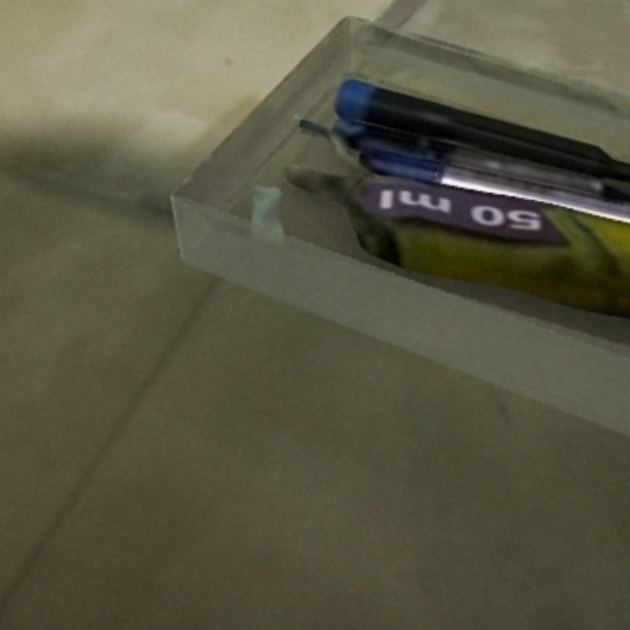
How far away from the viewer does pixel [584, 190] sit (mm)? Around 307 mm.
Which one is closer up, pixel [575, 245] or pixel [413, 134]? I'd say pixel [575, 245].
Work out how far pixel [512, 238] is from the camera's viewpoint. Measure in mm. 287 mm from the camera.
